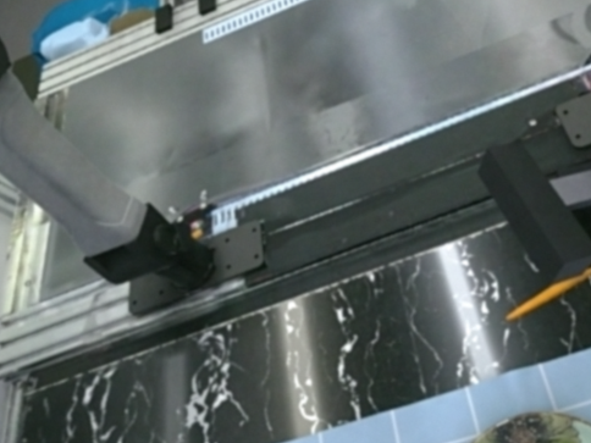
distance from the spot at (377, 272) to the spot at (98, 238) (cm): 30
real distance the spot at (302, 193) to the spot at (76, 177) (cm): 27
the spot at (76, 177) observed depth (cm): 62
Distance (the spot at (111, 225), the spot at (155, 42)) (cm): 56
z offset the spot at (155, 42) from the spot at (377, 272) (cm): 41
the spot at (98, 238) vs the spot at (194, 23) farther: spot at (194, 23)
